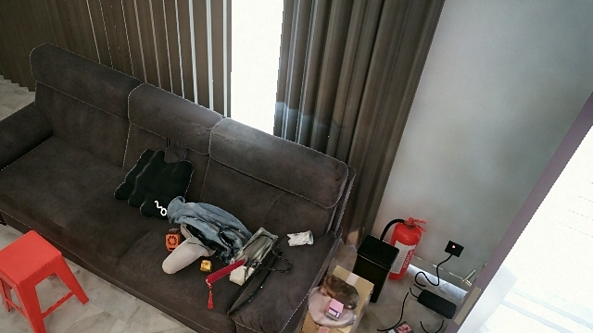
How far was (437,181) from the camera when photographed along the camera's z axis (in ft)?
8.84

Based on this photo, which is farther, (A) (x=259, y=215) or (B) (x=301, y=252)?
(A) (x=259, y=215)

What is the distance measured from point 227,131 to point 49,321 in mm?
1444

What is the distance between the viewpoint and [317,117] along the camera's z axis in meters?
2.67

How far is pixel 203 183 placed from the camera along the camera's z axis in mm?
2756

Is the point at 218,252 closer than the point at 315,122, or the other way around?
the point at 218,252

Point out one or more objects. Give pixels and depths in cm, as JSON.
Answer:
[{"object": "cream bag", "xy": [241, 270], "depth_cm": 234.5}, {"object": "fire extinguisher", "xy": [406, 230], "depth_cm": 281.2}, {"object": "red stool", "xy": [37, 257], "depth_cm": 241.5}, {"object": "pale pinkish disc", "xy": [318, 302], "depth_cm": 239.3}]

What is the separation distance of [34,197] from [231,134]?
3.894 feet

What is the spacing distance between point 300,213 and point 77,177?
136.1 cm

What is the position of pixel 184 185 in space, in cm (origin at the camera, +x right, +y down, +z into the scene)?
(-62.5, 10.6, 269.6)

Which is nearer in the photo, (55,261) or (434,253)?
(55,261)

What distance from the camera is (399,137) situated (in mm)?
2492

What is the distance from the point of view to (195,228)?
2.45m

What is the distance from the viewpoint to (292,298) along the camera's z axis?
225.4 cm

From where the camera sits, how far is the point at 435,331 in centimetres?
283.7

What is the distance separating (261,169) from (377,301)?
1145 mm

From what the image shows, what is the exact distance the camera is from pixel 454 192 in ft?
8.79

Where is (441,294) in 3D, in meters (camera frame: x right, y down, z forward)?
(0.912, 0.807, 3.029)
